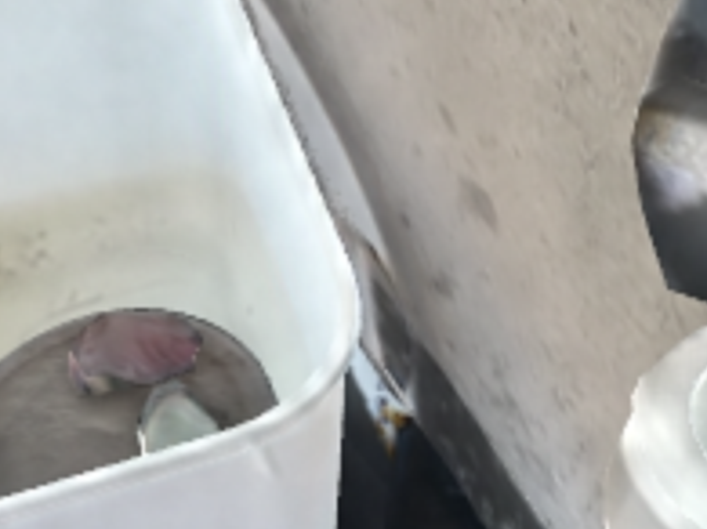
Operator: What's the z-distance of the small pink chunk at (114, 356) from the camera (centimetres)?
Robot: Around 61.5 centimeters.
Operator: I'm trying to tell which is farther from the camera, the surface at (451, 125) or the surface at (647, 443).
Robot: The surface at (451, 125).
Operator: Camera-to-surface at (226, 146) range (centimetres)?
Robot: Around 61.5 centimeters.
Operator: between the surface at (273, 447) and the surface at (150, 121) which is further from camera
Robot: The surface at (150, 121).
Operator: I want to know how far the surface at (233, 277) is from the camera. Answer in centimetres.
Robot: Around 64.7 centimeters.
